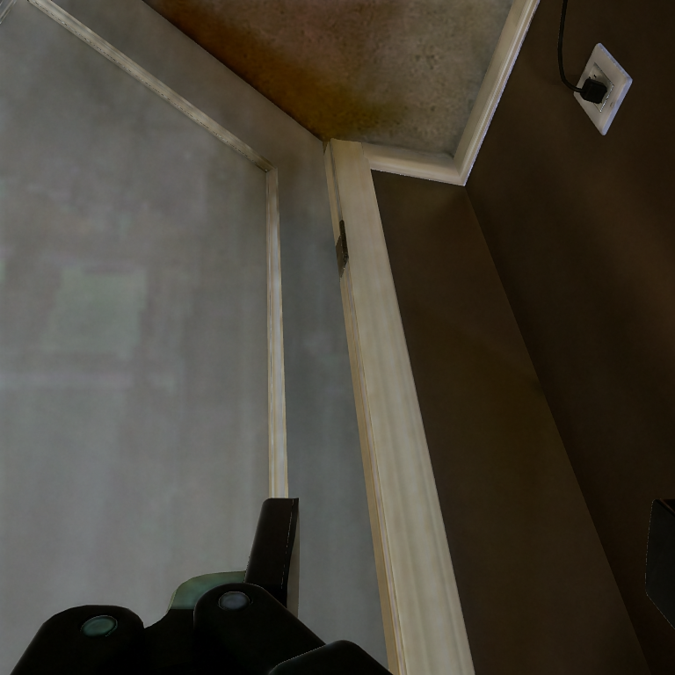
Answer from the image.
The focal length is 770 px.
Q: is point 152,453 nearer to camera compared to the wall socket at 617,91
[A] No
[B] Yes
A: B
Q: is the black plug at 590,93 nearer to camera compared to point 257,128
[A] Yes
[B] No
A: A
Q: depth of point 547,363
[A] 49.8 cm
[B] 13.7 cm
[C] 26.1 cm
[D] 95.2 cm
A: D
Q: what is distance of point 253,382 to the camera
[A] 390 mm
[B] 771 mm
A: B
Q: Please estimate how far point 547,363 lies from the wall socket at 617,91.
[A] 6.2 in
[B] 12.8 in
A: B
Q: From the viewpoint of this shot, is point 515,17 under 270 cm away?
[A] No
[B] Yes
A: B
